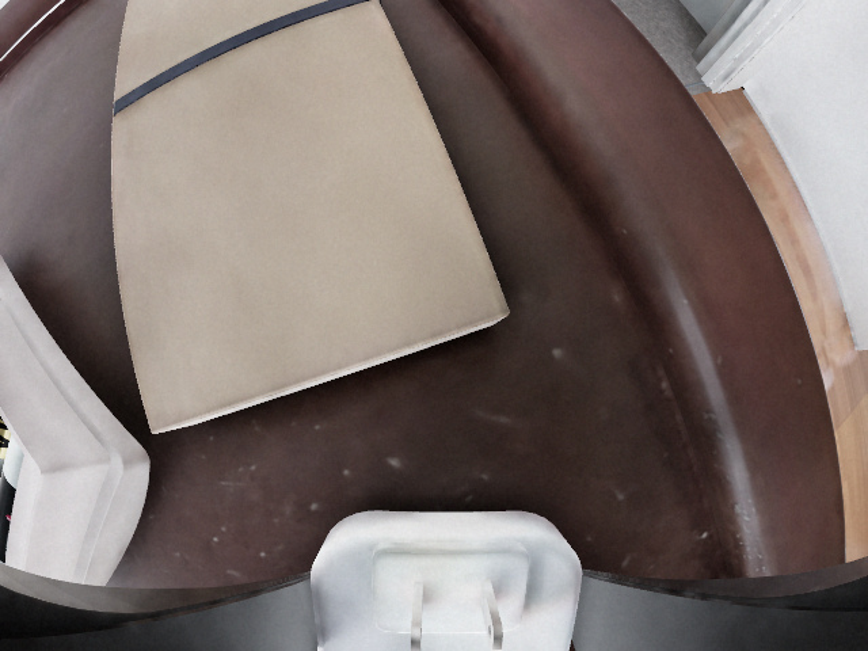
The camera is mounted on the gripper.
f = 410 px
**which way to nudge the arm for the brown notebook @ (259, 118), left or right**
Left

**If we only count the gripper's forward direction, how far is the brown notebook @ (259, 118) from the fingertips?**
24 mm

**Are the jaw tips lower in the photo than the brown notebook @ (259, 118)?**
Yes

